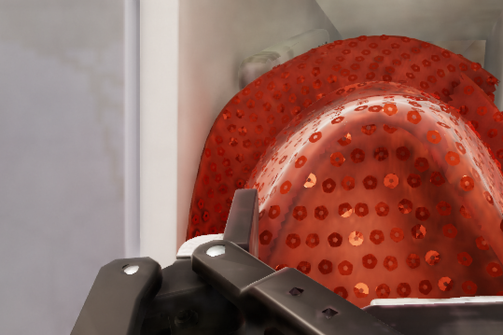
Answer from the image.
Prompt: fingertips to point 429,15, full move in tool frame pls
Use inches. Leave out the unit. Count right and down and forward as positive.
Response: (4.2, -1.4, 14.2)

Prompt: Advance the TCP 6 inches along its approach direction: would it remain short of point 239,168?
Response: no

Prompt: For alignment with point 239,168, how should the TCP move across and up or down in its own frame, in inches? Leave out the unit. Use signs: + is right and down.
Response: (-2.3, 0.8)

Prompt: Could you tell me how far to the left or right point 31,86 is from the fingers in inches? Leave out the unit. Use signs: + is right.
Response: -6.1

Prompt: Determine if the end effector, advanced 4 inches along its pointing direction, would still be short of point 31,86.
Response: no

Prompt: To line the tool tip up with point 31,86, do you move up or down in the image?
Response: up

